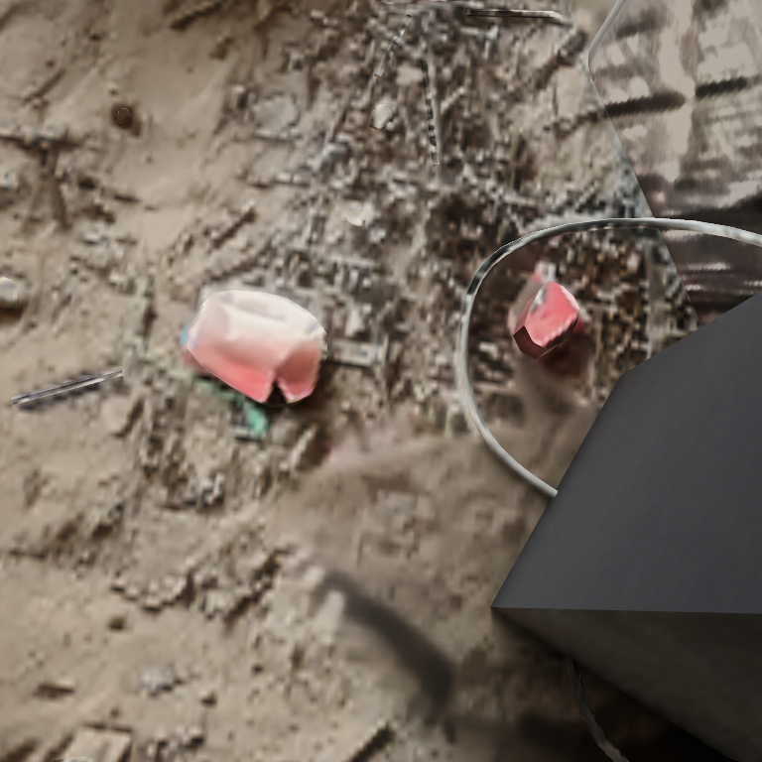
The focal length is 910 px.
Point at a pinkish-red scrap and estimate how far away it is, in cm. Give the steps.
Location: (541, 316)
Edges: (519, 347), (571, 294)
Span in the image = √((571 − 519)² + (347 − 294)²) = 74 px
Physical span ≈ 3.9 cm
Depth = focal length × physical span ÷ span in the image = 910 × 3.9 ÷ 74 = 48.0 cm
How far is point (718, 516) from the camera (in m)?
0.27
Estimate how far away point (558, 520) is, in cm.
43.2
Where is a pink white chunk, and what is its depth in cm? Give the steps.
Location: (256, 325)
Edges: (199, 306), (319, 378)
Span in the image = √((319 − 199)² + (378 − 306)²) = 140 px
Physical span ≈ 7.3 cm
Depth = focal length × physical span ÷ span in the image = 910 × 7.3 ÷ 140 = 47.5 cm
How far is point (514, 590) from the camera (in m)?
0.43
